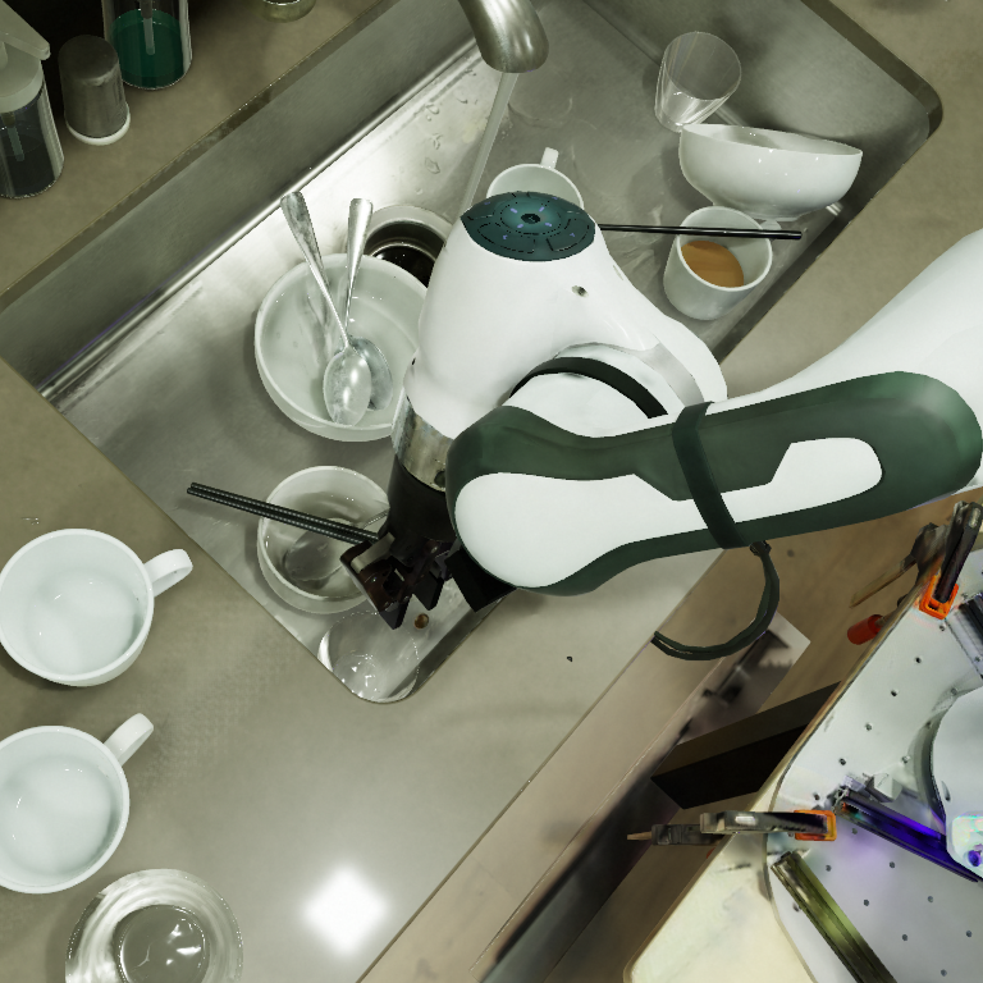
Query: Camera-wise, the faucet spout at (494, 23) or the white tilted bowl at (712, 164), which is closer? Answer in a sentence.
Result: The closer one is the faucet spout.
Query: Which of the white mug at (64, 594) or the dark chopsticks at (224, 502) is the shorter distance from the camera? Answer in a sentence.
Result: The nearer one is the white mug.
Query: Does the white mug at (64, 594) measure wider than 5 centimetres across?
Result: yes
